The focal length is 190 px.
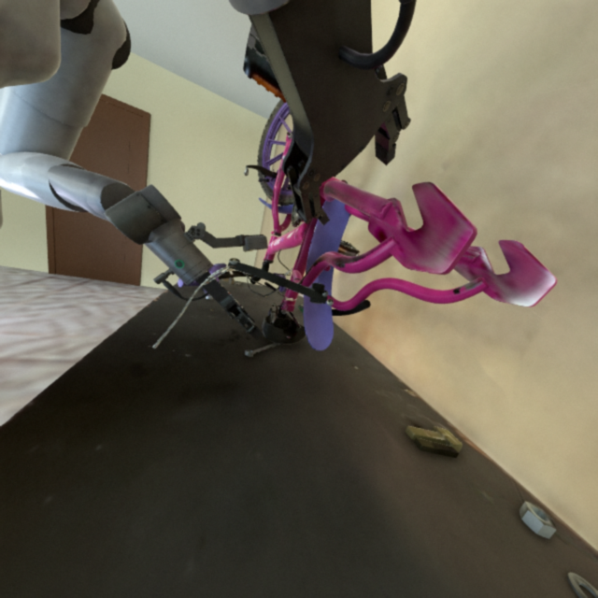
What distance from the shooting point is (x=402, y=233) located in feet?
0.420

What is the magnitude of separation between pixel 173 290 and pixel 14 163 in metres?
0.320

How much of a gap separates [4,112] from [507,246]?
0.689 m

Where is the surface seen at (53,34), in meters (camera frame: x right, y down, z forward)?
(-0.223, -0.240, 0.176)

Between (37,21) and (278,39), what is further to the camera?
(37,21)

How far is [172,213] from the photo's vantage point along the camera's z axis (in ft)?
0.977

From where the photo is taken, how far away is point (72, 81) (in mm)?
283

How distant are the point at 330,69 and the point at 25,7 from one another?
27.1 centimetres

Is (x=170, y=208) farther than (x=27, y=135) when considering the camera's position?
No

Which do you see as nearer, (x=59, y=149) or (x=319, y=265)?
(x=319, y=265)

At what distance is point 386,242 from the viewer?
135 millimetres

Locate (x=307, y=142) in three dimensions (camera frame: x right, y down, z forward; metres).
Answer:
(0.006, -0.100, 0.124)

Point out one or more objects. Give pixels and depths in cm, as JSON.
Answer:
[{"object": "loose silver nut", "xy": [534, 520], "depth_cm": 19.7}, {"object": "loose silver washer", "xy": [574, 580], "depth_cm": 16.6}]

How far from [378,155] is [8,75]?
13.10 inches

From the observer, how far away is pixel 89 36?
10.12 inches

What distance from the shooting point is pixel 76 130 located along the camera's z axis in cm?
33.9

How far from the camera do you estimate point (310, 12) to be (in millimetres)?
74

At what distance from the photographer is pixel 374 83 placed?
0.110m
